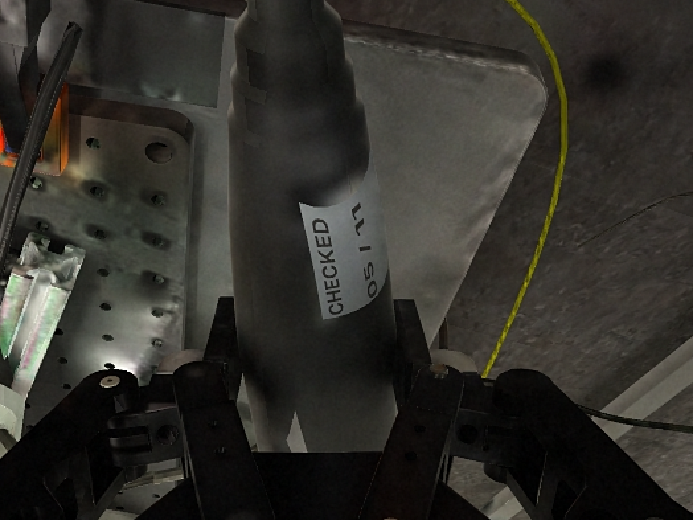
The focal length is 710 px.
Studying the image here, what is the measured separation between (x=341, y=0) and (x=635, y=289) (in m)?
0.87

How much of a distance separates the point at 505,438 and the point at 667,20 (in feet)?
3.46

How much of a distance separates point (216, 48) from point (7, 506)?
7.05 inches

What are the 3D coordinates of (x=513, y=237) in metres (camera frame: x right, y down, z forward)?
(0.321, -0.044, 1.369)

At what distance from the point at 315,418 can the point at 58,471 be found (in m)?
0.07

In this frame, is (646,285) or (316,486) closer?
(316,486)

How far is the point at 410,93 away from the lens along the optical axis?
0.27 m

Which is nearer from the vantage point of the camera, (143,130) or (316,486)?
(316,486)

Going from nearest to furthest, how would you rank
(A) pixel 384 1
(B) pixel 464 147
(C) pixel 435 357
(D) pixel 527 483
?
(D) pixel 527 483 < (C) pixel 435 357 < (B) pixel 464 147 < (A) pixel 384 1

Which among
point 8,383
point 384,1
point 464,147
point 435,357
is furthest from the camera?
point 384,1

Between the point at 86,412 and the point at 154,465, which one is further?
the point at 154,465

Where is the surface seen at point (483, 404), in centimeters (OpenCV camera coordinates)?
(3.3, 3.4, 17.1)

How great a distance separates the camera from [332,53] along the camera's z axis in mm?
127

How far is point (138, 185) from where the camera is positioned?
0.950 ft

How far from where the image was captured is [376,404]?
0.21 m

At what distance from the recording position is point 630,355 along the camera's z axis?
64.67 inches

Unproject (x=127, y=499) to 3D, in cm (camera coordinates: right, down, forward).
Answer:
(-15.5, 16.9, 49.7)

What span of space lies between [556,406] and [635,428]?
6.203 ft

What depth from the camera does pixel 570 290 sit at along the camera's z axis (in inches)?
58.29

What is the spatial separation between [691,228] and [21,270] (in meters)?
1.32

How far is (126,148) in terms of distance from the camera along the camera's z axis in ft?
0.91

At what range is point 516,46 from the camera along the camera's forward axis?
1.08 m

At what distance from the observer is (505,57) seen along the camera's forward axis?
0.887ft
